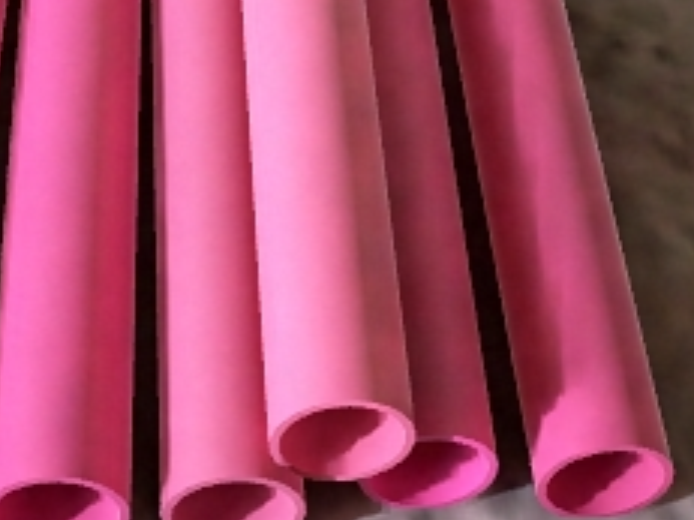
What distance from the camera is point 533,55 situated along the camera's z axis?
405 mm

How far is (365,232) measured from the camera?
352 millimetres

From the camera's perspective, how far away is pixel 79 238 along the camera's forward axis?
1.195ft

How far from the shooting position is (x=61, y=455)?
1.102ft

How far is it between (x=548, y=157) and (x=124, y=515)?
109mm

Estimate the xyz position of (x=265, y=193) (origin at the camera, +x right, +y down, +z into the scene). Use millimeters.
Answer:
(-15, -12, 362)

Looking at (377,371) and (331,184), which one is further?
(331,184)

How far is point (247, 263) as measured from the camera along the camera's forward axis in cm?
36.5

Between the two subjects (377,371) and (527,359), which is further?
(527,359)

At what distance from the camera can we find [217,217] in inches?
14.59

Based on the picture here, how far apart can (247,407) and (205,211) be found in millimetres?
44

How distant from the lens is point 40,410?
1.120 ft

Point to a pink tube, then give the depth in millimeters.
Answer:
[76, 317], 354 millimeters

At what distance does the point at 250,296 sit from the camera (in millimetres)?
361

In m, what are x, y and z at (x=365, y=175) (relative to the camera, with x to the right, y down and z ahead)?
(0.003, -0.015, 0.362)

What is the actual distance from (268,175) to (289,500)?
0.058 metres

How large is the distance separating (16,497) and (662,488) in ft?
0.377

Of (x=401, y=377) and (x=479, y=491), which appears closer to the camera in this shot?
(x=401, y=377)
